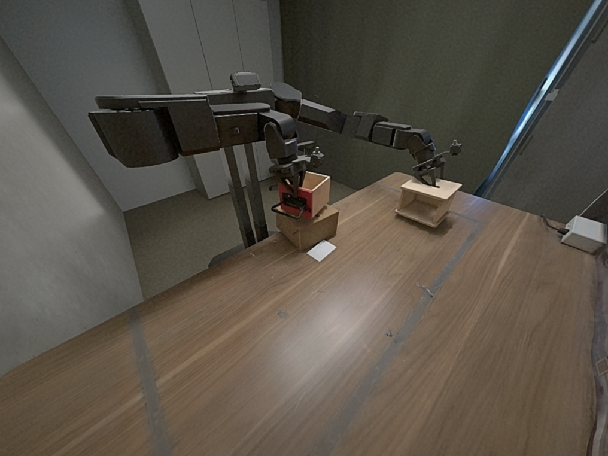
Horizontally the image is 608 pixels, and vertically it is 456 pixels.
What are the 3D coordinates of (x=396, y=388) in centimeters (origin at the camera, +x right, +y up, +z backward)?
(16.9, -29.3, -36.1)

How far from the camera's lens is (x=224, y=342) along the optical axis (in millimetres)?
428

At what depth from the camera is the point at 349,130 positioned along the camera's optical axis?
3.008 ft

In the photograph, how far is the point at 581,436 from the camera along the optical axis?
1.017 feet

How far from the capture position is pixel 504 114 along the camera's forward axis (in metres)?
1.491

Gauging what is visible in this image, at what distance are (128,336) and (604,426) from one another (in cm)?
85.9

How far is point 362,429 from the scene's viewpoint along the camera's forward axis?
320 mm

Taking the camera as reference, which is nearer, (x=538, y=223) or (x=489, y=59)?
(x=538, y=223)

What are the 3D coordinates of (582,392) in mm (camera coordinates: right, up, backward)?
(495, -293, -352)

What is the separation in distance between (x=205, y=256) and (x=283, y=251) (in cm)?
146.6

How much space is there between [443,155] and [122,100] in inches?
88.38

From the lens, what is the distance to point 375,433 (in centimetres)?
31.7

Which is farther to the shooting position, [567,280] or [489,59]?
[489,59]

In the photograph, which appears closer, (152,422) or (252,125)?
(152,422)

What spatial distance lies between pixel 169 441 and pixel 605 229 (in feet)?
4.110

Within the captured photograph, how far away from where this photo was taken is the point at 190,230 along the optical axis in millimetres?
2135

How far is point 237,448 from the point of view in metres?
0.307
